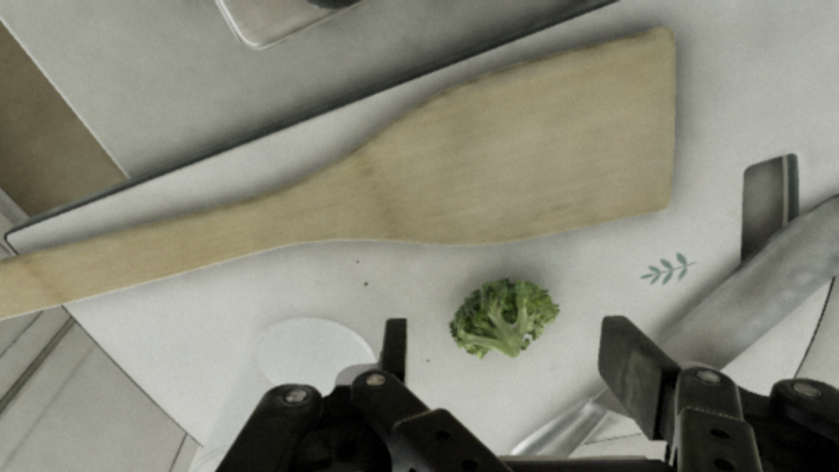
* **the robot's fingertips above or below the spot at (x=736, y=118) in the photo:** below
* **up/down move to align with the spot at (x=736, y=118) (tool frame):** 7.3 centimetres up
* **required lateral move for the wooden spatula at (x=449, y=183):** left
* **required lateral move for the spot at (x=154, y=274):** left
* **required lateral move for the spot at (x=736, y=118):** right
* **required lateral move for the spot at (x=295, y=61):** left
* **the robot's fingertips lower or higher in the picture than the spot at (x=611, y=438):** higher
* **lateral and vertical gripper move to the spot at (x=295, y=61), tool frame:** 7.0 centimetres left / 9.1 centimetres up
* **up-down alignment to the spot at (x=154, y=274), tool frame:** 1.4 centimetres up
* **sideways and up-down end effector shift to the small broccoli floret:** 0.9 centimetres right / 0.4 centimetres up
